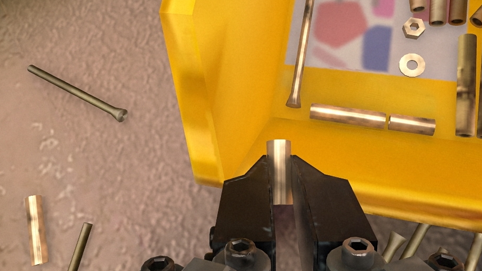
<question>how far to strafe and how far to raise or lower to aim at the small gold nut @ [409, 34]
Use m.</question>
<answer>Right 0.072 m, up 0.036 m.</answer>
<question>how far to strafe and how far to raise or lower to aim at the long metal fastener @ [304, 36]
Use m.</question>
<answer>Right 0.018 m, up 0.034 m.</answer>
<question>Tell me the along-axis distance from the gripper's tips to the long metal fastener @ [304, 36]. Use m.</question>
<answer>About 0.090 m.</answer>
